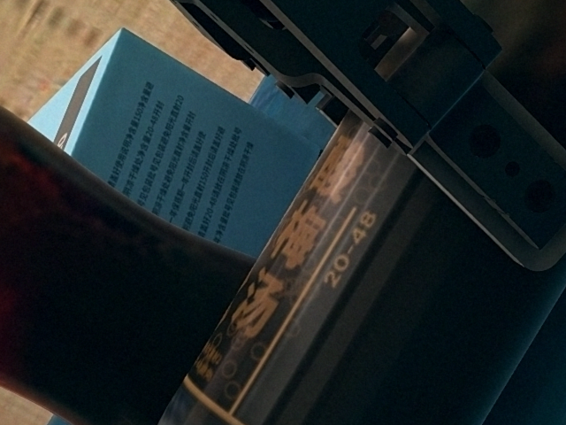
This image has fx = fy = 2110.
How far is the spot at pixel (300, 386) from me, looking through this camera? 41.8 cm.
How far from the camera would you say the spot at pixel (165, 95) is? 61.5 cm.
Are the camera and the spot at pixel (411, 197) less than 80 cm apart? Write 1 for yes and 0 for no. 1
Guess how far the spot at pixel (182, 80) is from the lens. 62.0 cm.
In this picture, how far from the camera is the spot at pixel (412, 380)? 41.8 cm.
